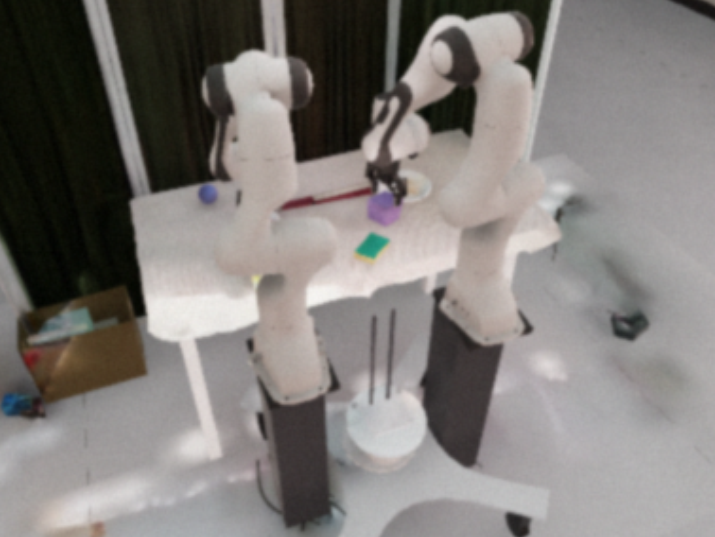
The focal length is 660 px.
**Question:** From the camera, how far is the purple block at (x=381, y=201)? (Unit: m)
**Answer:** 1.92 meters

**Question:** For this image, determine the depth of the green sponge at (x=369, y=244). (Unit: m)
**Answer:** 1.84 meters

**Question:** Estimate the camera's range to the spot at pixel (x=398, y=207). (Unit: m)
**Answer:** 1.93 meters

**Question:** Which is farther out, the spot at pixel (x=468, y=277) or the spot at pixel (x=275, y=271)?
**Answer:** the spot at pixel (x=468, y=277)

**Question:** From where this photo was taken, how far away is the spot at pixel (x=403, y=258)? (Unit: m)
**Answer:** 1.84 meters

